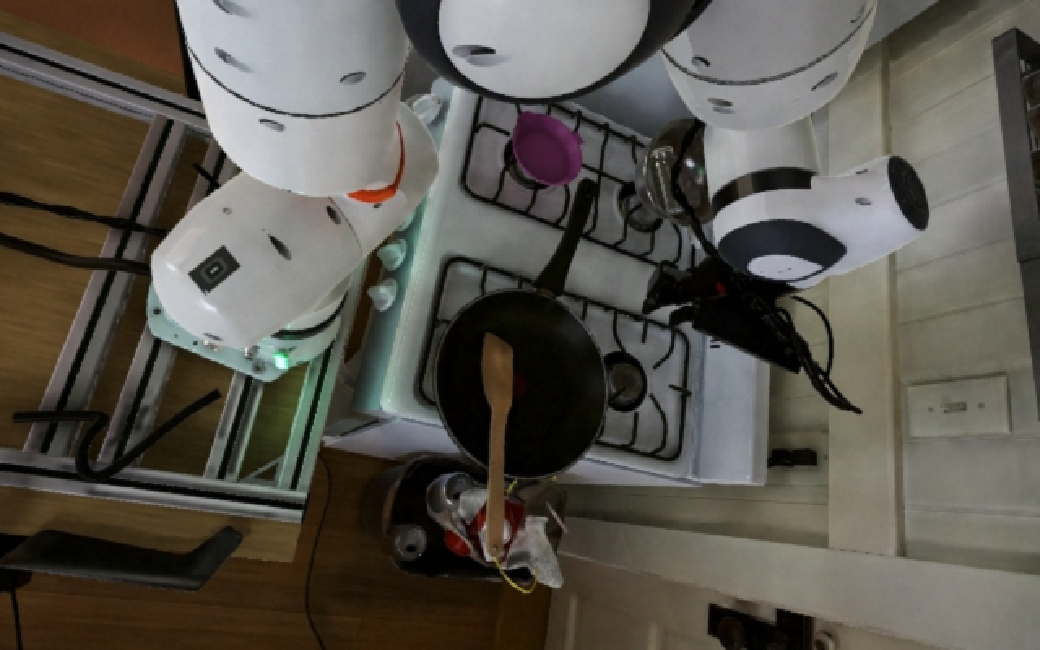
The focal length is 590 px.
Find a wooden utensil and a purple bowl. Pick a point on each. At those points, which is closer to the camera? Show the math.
Wooden utensil: pixel (501, 397), depth ≈ 81.5 cm
Purple bowl: pixel (563, 163), depth ≈ 98.1 cm
Depths: 81.5 < 98.1
Closer to the camera: wooden utensil
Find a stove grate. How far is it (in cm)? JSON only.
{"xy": [628, 138], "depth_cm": 108.9}
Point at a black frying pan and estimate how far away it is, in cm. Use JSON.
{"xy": [567, 372], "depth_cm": 89.1}
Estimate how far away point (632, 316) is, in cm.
100.8
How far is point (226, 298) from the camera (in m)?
0.401
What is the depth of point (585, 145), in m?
1.081
